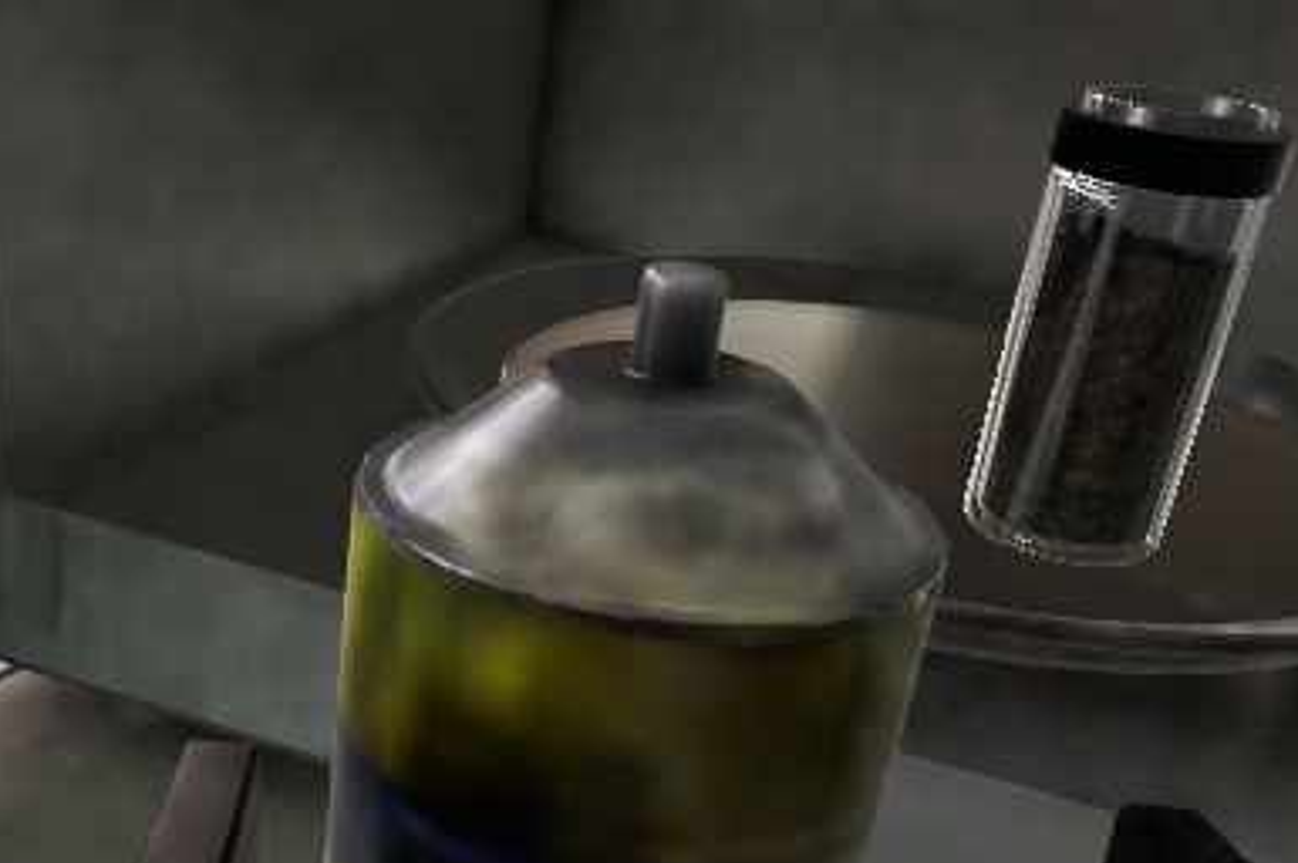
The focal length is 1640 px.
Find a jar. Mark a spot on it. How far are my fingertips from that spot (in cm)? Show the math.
Where the fingertips would meet: pixel (661, 816), depth ≈ 17.1 cm
Jar: pixel (1110, 412), depth ≈ 33.8 cm
Ahead = object depth - fingertip depth = 33.8 - 17.1 = 16.7 cm
Right of the fingertips ≈ 11.7 cm
Down from the fingertips ≈ -6.9 cm
Distance = sqrt(ahead^2 + right^2 + down^2) = sqrt(16.7^2 + 11.7^2 + (-6.9)^2) = 21.5 cm
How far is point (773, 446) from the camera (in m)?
0.145
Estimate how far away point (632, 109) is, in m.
0.600
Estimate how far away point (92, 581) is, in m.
0.365
